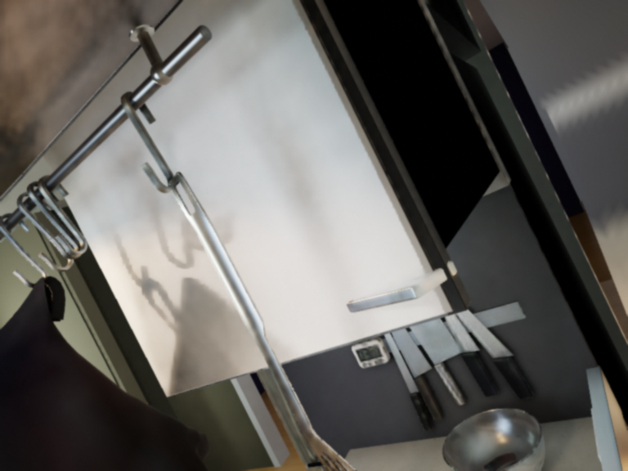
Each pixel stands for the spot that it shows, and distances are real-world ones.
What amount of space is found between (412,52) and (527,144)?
64.69 inches

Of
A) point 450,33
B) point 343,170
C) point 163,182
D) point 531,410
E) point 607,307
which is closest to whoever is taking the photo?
point 343,170

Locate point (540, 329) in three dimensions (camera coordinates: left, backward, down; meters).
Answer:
(-0.460, -0.883, 0.191)

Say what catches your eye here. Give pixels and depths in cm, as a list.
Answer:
- hanging utensil (251, 321): 30.3 cm
- kitchen knife (471, 354): 94.7 cm
- kitchen timer (372, 354): 104.8 cm
- cleaver (441, 340): 97.6 cm
- metal hook (148, 141): 29.7 cm

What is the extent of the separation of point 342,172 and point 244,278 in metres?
0.134

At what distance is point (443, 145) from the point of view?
497mm

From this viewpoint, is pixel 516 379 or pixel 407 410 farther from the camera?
pixel 407 410

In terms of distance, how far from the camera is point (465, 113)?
0.723 m

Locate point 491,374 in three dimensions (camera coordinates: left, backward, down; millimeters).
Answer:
(-389, -954, 303)

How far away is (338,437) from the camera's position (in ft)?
3.949

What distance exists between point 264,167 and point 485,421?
847 mm

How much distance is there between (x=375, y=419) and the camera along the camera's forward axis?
1129 mm

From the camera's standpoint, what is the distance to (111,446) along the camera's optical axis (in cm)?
38.5

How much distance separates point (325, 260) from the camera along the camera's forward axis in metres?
0.341

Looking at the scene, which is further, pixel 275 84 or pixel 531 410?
pixel 531 410

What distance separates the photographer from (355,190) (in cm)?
31.5

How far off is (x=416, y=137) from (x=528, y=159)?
180.8cm

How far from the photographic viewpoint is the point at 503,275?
89.0 centimetres
